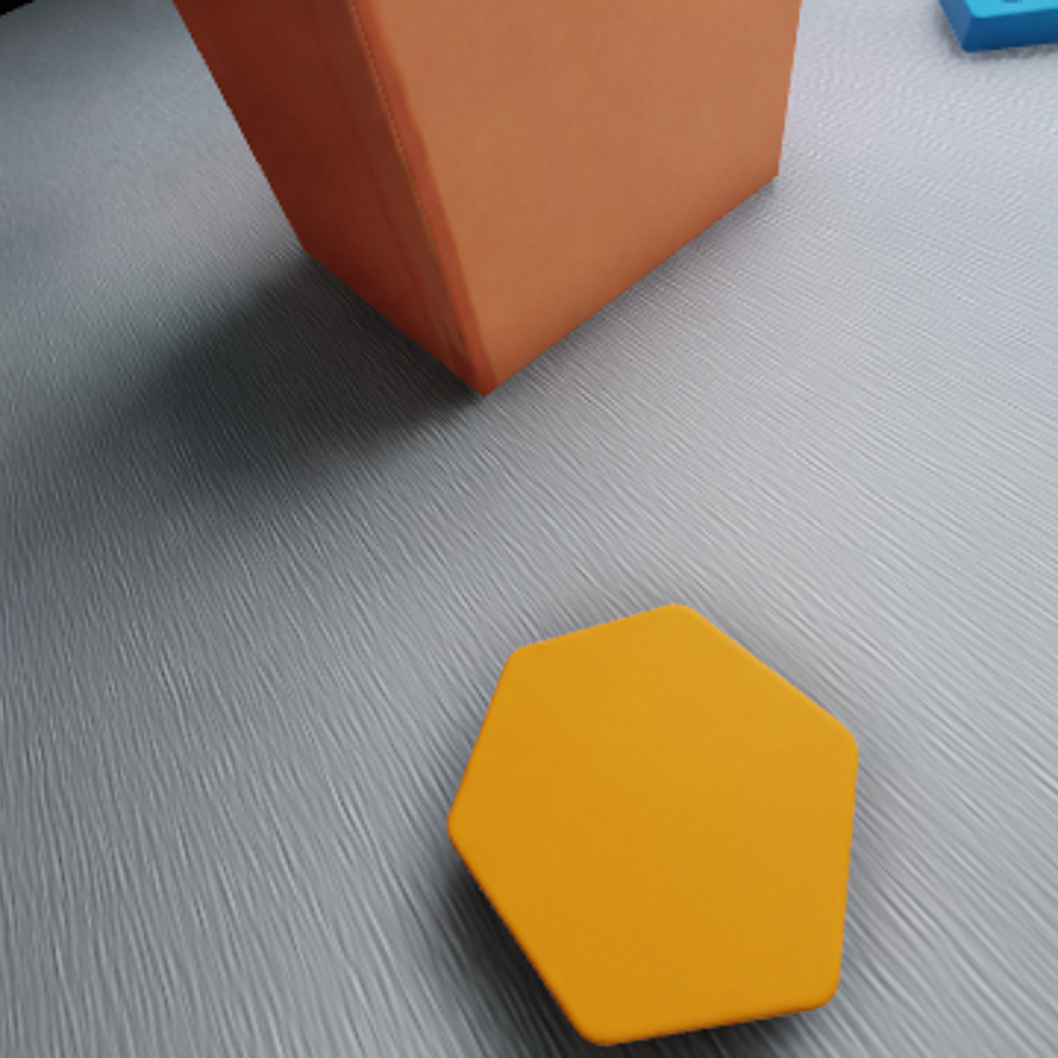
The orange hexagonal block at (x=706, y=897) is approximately 48 mm in width.
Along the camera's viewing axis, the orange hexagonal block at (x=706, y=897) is 71 mm out.
